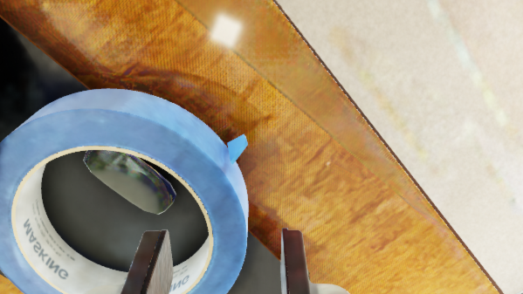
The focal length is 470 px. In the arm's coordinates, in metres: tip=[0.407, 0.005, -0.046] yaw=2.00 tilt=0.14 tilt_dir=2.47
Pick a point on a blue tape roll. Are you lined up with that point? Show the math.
Blue tape roll: pixel (35, 270)
Going straight down, the gripper lands at: (223, 222)
Error right in the picture ≈ -0.080 m
Error up in the picture ≈ -0.024 m
Picture right, in the arm's axes = (cos(yaw), sin(yaw)) = (cos(2.00), sin(2.00)) = (-0.416, 0.909)
Picture up, in the arm's axes = (-sin(yaw), cos(yaw)) = (-0.909, -0.416)
Move = error right × picture right + error up × picture up = -0.080 × (-0.416, 0.909) + (-0.024) × (-0.909, -0.416) = (0.055, -0.063) m
Goal = tip + move = (0.407, 0.005) + (0.055, -0.063) = (0.462, -0.058) m
Distance to move = √(0.055² + (-0.063)²) = 0.084 m
Lined up (within 0.02 m)? 0.084 ≥ 0.02, so no
